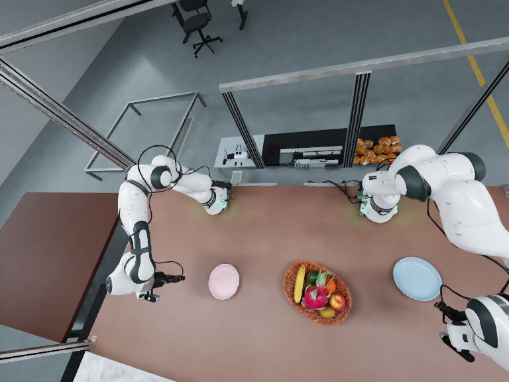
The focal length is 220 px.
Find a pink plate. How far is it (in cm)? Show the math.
Position in the image: (223, 279)
Endpoints: (208, 281), (239, 281)
Span in pixels = 239 - 208 = 31 px
True span ~ 19.4 cm
Depth = focal length * true span / span in pixels = 220 * 19.4 / 31 = 137.7 cm
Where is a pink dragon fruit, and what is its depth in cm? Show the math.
Position in the image: (313, 301)
Endpoints: (311, 310), (325, 272)
Span in pixels = sqrt((325 - 311)**2 + (310 - 272)**2) = 40 px
True span ~ 20.6 cm
Depth = focal length * true span / span in pixels = 220 * 20.6 / 40 = 113.3 cm
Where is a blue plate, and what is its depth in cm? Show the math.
Position in the image: (418, 282)
Endpoints: (403, 293), (431, 265)
Span in pixels = sqrt((431 - 403)**2 + (293 - 265)**2) = 40 px
True span ~ 19.7 cm
Depth = focal length * true span / span in pixels = 220 * 19.7 / 40 = 108.3 cm
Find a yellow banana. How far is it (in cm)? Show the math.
Position in the image: (300, 284)
Endpoints: (296, 302), (302, 264)
Span in pixels = sqrt((302 - 296)**2 + (302 - 264)**2) = 38 px
True span ~ 19.1 cm
Depth = focal length * true span / span in pixels = 220 * 19.1 / 38 = 110.6 cm
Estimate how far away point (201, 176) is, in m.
1.239
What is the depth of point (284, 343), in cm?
111.2
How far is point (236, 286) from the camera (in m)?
1.293
